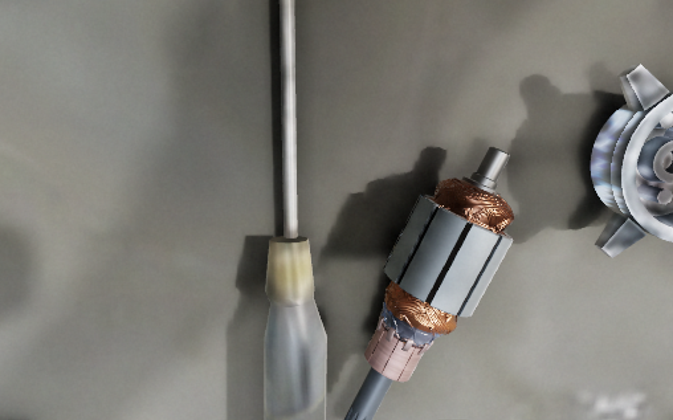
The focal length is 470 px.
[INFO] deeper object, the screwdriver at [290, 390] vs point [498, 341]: point [498, 341]
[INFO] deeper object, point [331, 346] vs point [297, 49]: point [331, 346]
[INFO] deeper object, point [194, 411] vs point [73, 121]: point [194, 411]
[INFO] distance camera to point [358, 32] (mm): 179
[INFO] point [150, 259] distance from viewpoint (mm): 194
